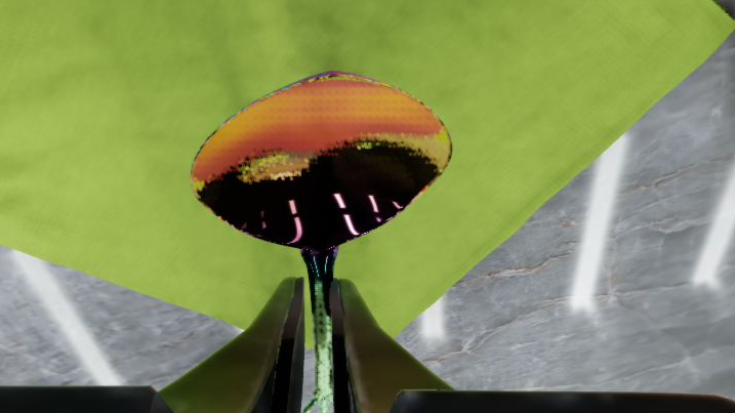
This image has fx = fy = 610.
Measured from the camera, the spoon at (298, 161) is 11 cm away.
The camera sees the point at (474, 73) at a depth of 19 cm.
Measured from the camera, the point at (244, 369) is 9 cm away.
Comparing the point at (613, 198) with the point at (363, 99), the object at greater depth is the point at (613, 198).
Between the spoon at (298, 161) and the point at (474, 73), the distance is 10 cm.
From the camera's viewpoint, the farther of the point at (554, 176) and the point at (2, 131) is the point at (554, 176).
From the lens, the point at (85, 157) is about 19 cm away.
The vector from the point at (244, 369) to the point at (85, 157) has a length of 13 cm.
